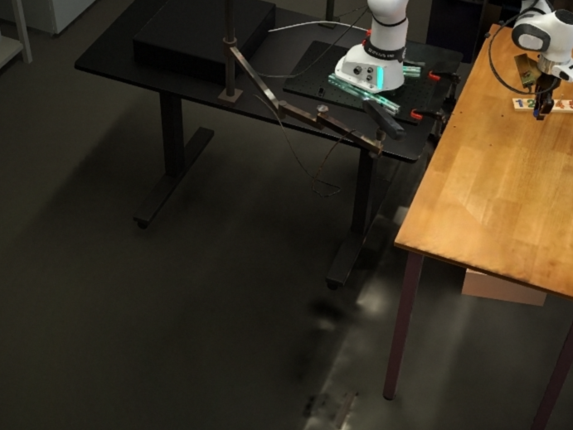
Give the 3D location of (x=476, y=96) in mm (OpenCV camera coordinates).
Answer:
(622, -388, 3027)

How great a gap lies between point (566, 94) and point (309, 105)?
85.7cm

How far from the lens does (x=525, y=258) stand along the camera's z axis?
99.07 inches

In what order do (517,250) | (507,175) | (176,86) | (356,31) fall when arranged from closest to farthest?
1. (517,250)
2. (507,175)
3. (176,86)
4. (356,31)

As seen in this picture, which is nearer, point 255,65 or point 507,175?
point 507,175

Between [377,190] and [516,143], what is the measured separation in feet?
2.87

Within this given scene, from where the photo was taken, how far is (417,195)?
8.794ft

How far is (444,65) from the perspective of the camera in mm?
3139

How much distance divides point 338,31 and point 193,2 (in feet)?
1.70

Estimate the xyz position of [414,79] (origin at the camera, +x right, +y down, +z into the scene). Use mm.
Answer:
(423, -450, 3058)

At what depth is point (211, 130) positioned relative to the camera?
152.97 inches

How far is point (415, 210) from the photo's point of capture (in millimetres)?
2633

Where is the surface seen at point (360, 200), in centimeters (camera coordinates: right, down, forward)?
(26.9, -5.1, 336.6)

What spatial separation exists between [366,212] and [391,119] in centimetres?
106.6

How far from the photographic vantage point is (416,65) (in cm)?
311.6

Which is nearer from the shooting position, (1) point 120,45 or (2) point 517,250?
(2) point 517,250

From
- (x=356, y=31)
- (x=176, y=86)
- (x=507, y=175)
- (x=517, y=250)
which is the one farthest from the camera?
(x=356, y=31)

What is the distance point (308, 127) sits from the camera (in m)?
2.88

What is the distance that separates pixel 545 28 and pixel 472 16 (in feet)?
5.79

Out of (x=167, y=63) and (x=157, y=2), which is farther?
(x=157, y=2)

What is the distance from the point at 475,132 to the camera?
289.2 centimetres

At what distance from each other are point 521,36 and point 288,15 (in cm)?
98.0

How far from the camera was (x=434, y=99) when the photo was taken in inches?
118.20
